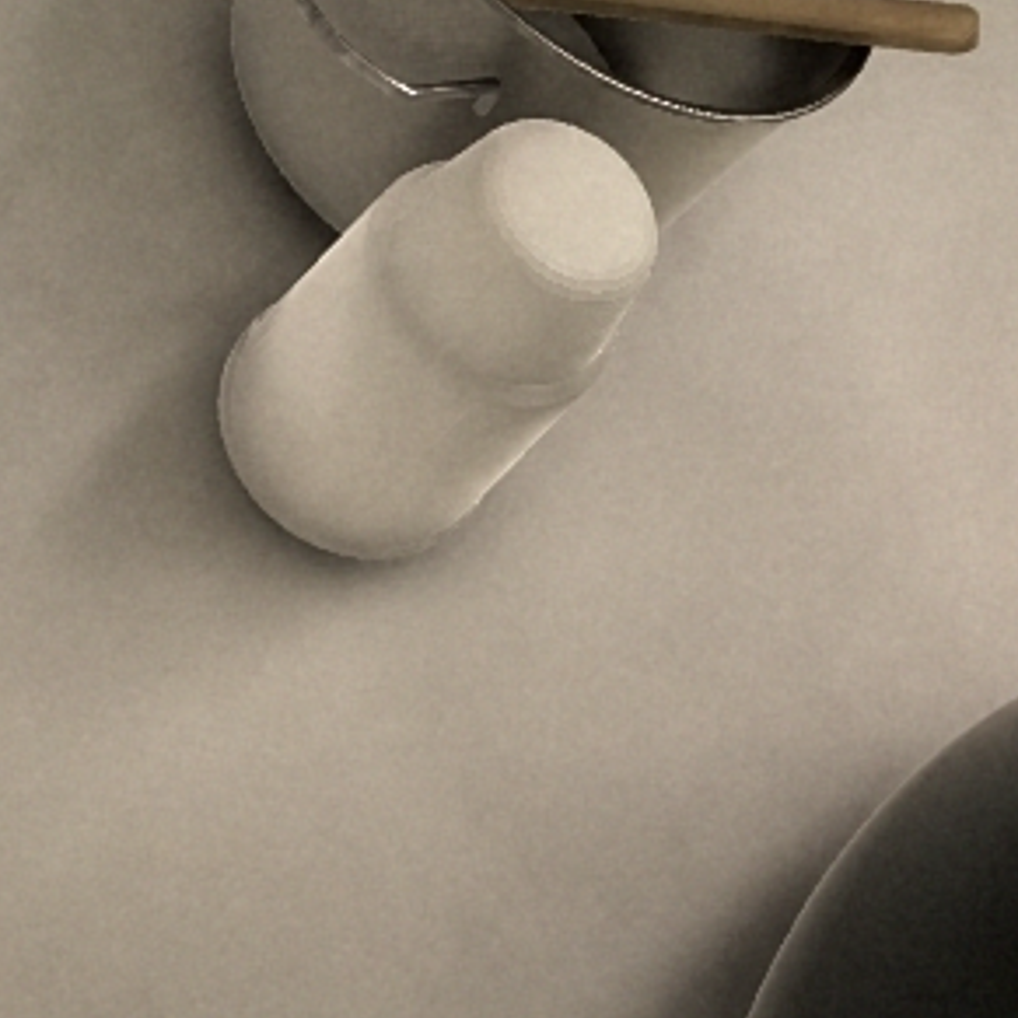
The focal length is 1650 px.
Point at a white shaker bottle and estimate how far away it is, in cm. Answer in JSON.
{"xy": [362, 355], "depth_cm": 22.3}
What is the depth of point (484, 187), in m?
0.209
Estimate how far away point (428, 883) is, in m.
0.236
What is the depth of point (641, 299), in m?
0.312
